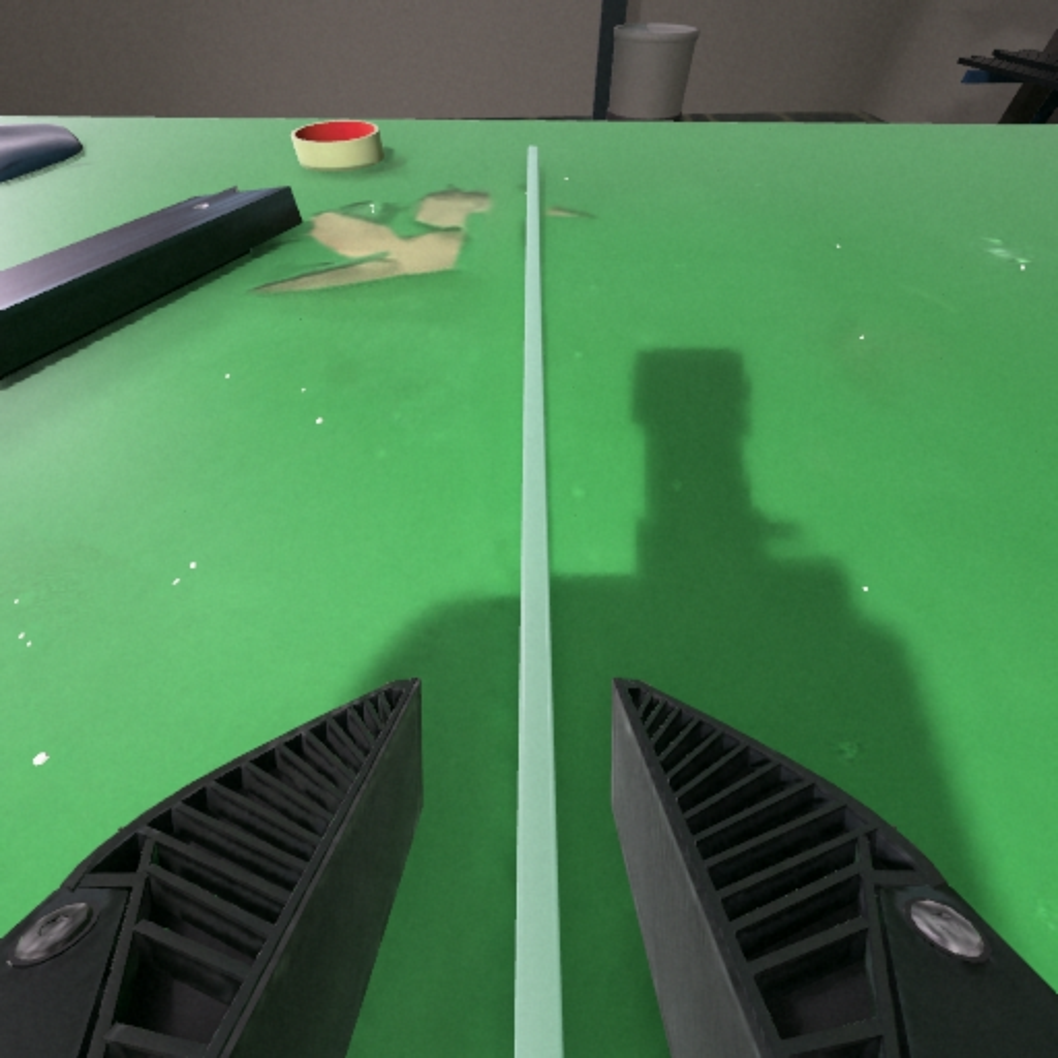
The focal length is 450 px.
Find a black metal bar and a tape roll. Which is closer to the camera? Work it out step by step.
Black metal bar: pixel (205, 240), depth ≈ 27.8 cm
Tape roll: pixel (339, 153), depth ≈ 40.8 cm
Comparison: 27.8 < 40.8
Answer: black metal bar
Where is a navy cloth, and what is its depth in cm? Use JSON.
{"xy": [19, 153], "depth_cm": 41.6}
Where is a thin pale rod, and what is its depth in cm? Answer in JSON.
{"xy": [530, 994], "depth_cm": 8.9}
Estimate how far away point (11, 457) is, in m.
0.192
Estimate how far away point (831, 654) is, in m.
0.139
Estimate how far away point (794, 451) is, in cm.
19.4
